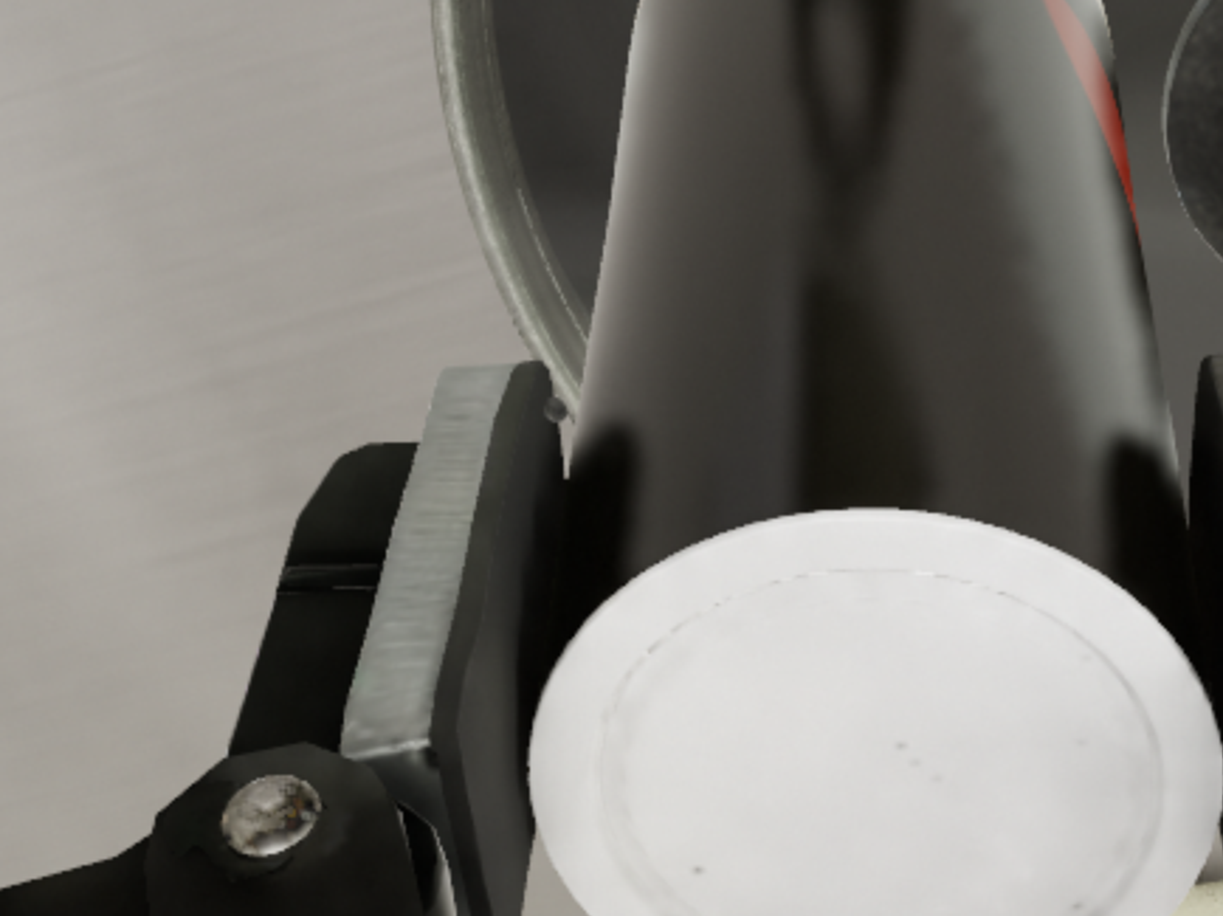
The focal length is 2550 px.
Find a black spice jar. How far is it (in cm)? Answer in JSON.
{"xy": [858, 274], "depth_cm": 15.5}
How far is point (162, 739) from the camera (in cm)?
53.7
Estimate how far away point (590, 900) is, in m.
0.151
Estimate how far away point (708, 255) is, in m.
0.161
